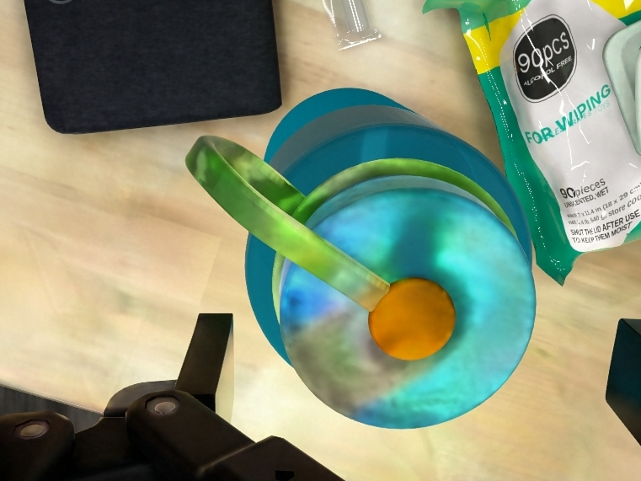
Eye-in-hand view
distance camera the clear plastic tube at <356, 16>
Report lengths in meters. No need to be exact. Answer: Maybe 0.35 m.
Is the spot at <295, 251> in front of the spot at <405, 469>, as seen from the camera? Answer: Yes
What depth does the camera see the spot at <82, 38> at, in meters? No need to be exact. Answer: The spot at <82, 38> sits about 0.34 m away.
Tell me how far into the scene the spot at <24, 336> sits, measured from the camera. Report lengths in meters. No need to be exact. Answer: About 0.40 m.
